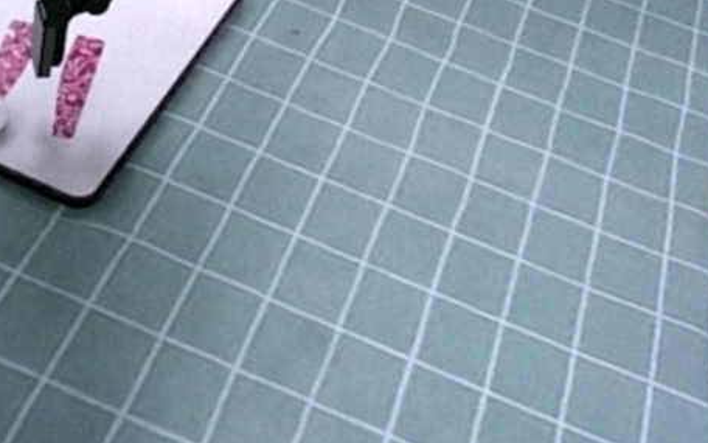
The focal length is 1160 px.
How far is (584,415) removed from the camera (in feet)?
1.973

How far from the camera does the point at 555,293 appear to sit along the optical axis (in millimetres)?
651

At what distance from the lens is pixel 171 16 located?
70.9 cm

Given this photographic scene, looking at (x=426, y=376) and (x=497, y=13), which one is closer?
(x=426, y=376)

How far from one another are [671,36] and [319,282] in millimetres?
378

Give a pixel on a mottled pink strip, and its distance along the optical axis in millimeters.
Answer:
(83,58), 664 millimeters

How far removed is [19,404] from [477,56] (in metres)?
0.393

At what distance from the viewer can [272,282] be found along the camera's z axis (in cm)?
60.3

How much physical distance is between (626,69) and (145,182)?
1.182 ft

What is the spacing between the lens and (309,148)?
67.5 centimetres

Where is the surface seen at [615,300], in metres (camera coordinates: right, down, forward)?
(0.145, 0.043, 0.660)

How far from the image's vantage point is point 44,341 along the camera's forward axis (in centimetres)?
54.4

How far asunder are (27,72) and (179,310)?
176 mm

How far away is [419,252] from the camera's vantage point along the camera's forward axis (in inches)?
25.37

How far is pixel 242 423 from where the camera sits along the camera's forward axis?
54.5 cm

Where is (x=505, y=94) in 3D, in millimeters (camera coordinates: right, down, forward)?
(97, -83, 754)
